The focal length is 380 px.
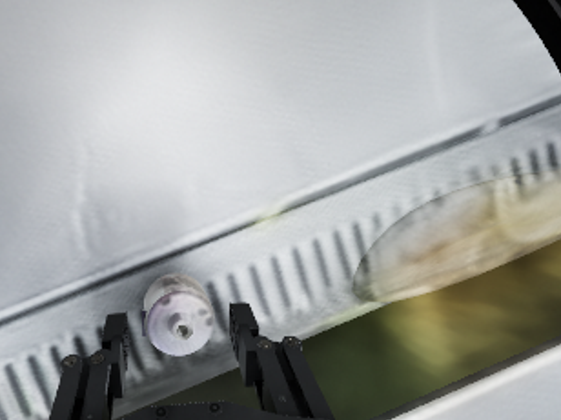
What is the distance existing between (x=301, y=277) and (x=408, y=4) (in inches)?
5.91

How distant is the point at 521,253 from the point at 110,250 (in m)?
0.22

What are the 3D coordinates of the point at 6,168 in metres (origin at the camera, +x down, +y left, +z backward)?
(-0.019, 0.128, -0.149)

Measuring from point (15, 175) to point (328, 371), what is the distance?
0.17 metres

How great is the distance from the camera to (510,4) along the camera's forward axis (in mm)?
234

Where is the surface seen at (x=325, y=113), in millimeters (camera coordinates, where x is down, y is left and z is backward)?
(-50, -18, -204)

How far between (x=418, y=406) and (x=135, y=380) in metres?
0.13

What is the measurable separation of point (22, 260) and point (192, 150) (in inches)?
3.88

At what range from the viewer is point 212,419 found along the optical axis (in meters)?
0.12

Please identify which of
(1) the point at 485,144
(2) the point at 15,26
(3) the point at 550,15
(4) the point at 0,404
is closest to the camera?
(3) the point at 550,15

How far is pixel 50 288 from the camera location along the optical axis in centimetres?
16.4

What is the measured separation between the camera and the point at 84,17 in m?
0.15

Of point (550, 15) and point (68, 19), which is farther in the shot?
point (68, 19)

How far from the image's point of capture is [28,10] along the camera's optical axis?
144mm

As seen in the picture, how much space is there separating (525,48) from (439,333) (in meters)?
0.16

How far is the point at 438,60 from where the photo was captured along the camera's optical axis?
223 millimetres

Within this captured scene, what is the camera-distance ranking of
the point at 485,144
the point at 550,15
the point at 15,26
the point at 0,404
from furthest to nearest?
the point at 485,144 > the point at 0,404 > the point at 15,26 > the point at 550,15

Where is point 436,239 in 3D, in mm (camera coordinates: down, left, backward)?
(14, -74, -227)

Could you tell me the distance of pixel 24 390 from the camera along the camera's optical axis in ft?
0.55

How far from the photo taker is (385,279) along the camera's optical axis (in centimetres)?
22.4

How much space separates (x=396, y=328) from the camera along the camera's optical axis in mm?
212
